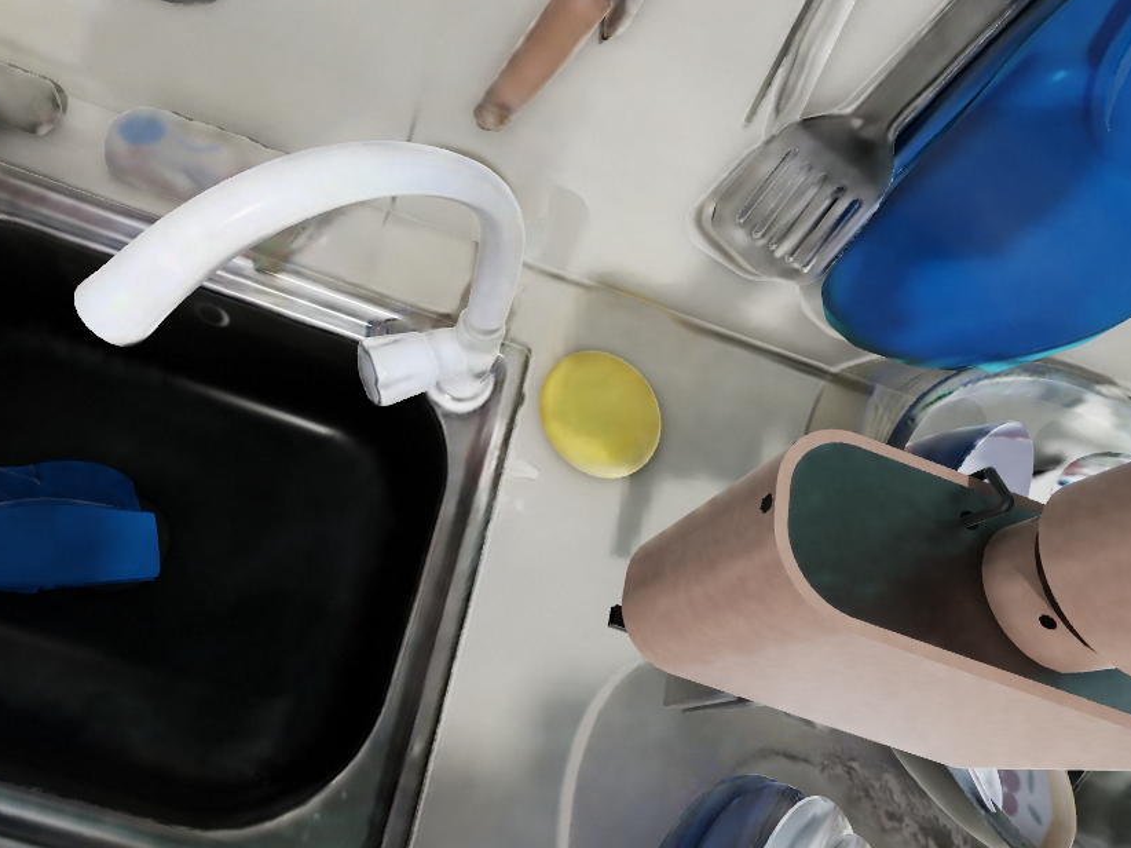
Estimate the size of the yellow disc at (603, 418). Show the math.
Actual span ≈ 9.4 cm
Opposite edges: (553, 367), (646, 461)
Span in the image = √((646 − 553)² + (461 − 367)²) = 132 px
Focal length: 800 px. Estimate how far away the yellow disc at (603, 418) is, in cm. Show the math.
Depth = focal length × actual span ÷ span in the image = 800 × 9.4 ÷ 132 = 57.0 cm
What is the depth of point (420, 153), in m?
0.301
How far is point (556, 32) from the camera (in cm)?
42.3
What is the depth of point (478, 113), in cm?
48.8
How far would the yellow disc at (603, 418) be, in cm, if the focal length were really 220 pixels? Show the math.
Depth = focal length × actual span ÷ span in the image = 220 × 9.4 ÷ 132 = 15.7 cm
